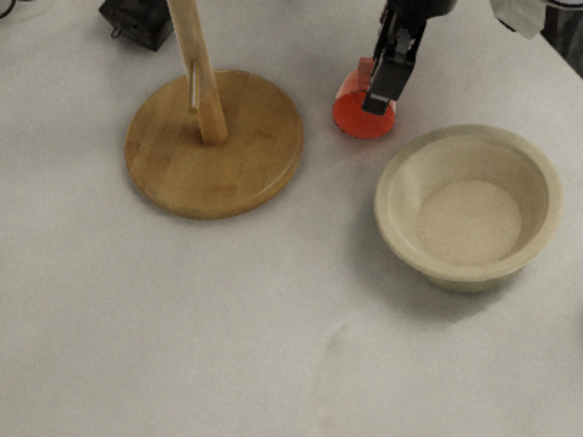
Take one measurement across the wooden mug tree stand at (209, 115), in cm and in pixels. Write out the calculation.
Actual span ~ 15.7 cm
Edge pixels: (148, 96), (304, 145)
Apparent span = sqrt((304 - 148)**2 + (145 - 96)**2) = 164 px
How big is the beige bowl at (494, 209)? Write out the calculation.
Actual span ~ 15.9 cm
Edge pixels: (374, 202), (564, 202)
Apparent span = 564 - 374 = 190 px
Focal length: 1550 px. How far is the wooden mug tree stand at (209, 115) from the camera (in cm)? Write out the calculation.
Distance from the camera = focal length * actual span / apparent span = 1550 * 15.7 / 164 = 148.4 cm
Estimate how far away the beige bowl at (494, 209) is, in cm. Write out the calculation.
Distance from the camera = focal length * actual span / apparent span = 1550 * 15.9 / 190 = 129.7 cm
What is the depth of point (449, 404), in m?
1.27
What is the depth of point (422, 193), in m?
1.35
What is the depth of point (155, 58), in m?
1.48
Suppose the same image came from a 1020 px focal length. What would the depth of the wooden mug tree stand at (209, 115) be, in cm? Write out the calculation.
Distance from the camera = focal length * actual span / apparent span = 1020 * 15.7 / 164 = 97.6 cm
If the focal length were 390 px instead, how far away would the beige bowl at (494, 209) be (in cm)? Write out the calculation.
Distance from the camera = focal length * actual span / apparent span = 390 * 15.9 / 190 = 32.6 cm
